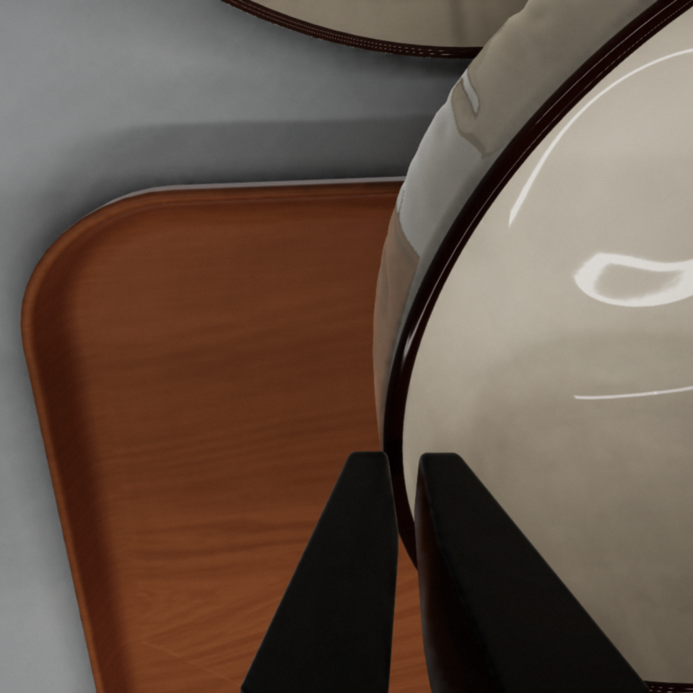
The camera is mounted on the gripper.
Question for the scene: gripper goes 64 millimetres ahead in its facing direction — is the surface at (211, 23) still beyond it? yes
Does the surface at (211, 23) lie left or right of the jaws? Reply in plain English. To line up with the surface at (211, 23), the gripper must shift left.
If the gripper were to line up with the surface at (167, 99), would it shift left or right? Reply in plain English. Compared with the jaws, the surface at (167, 99) is off to the left.
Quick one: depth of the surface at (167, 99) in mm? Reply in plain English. In camera coordinates, the surface at (167, 99) has a depth of 162 millimetres.
